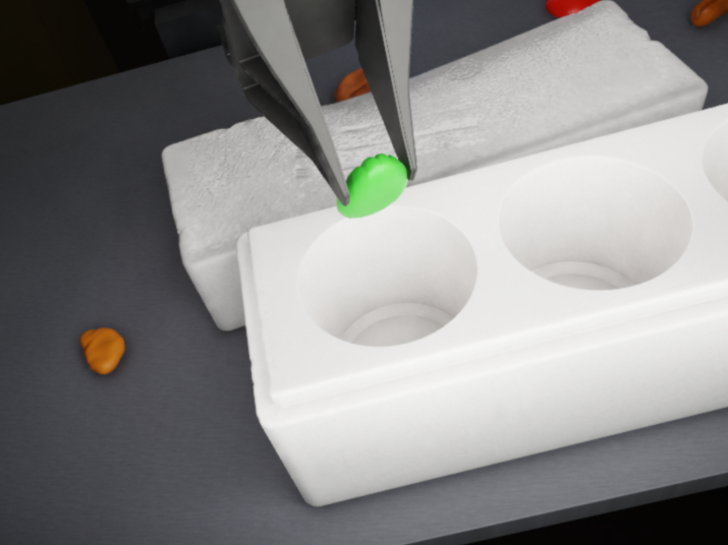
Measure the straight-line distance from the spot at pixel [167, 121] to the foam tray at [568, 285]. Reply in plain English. Roughly 45.4 centimetres in a straight line.
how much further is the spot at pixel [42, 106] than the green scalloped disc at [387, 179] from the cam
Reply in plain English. Looks like 46.6 centimetres.
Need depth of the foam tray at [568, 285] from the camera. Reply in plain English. The depth is 48.1 centimetres.
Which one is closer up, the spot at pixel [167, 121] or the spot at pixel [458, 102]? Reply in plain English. The spot at pixel [458, 102], I think.
